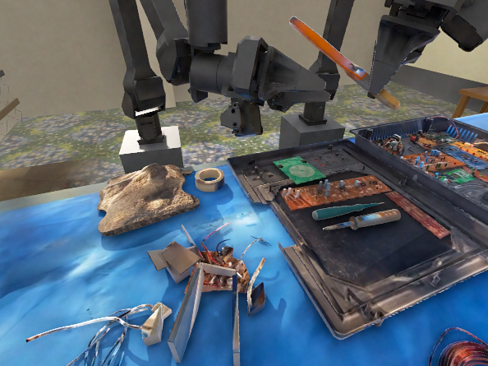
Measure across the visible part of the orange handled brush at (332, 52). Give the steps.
Actual span ≈ 14.0 cm
Opposite edges: (290, 17), (369, 84)
Span in the image = √((369 − 290)² + (84 − 17)²) = 104 px
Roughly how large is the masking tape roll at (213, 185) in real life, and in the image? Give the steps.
Actual span ≈ 5.4 cm
Opposite edges: (194, 179), (224, 179)
Span in the image = 224 − 194 = 30 px
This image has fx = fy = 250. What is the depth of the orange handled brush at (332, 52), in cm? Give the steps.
Distance = focal length × actual span / span in the image = 250 × 14.0 / 104 = 33.7 cm
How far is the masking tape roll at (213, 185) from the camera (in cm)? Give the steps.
Distance = focal length × actual span / span in the image = 250 × 5.4 / 30 = 45.0 cm
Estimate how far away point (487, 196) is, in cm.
42.7
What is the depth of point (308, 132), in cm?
68.6
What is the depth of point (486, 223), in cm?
36.6
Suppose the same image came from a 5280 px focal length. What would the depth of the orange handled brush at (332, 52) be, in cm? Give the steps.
Distance = focal length × actual span / span in the image = 5280 × 14.0 / 104 = 710.8 cm
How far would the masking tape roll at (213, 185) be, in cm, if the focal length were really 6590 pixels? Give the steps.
Distance = focal length × actual span / span in the image = 6590 × 5.4 / 30 = 1186.2 cm
